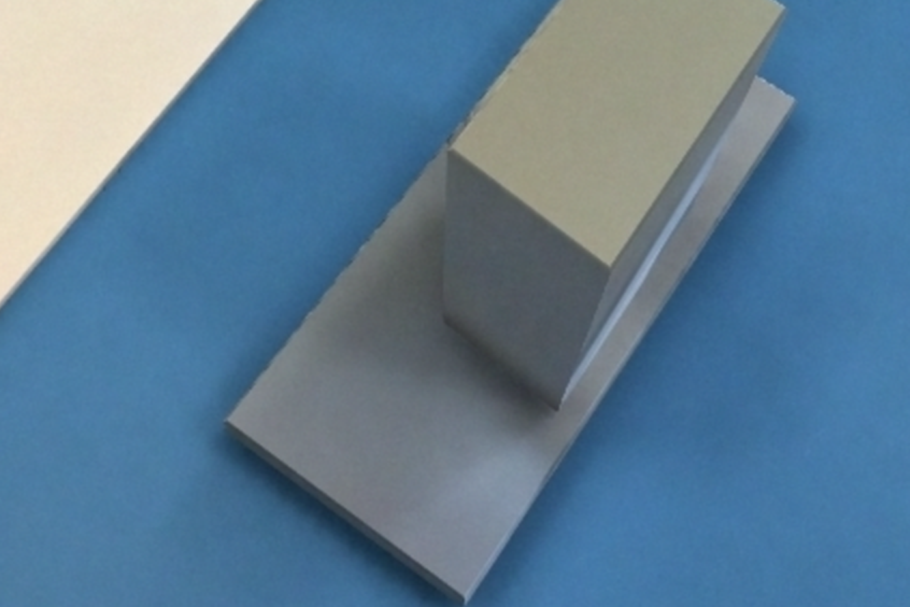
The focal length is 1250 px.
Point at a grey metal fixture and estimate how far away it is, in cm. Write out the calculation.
Pixel: (418, 425)
Edge pixels: (428, 161), (649, 326)
Size in the image = √((649 − 428)² + (326 − 161)²) = 276 px
Physical size ≈ 6.4 cm
Distance from the camera = focal length × physical size / size in the image = 1250 × 6.4 / 276 = 29.0 cm
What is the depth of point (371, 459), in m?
0.26
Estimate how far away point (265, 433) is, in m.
0.26
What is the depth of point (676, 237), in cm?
28.9
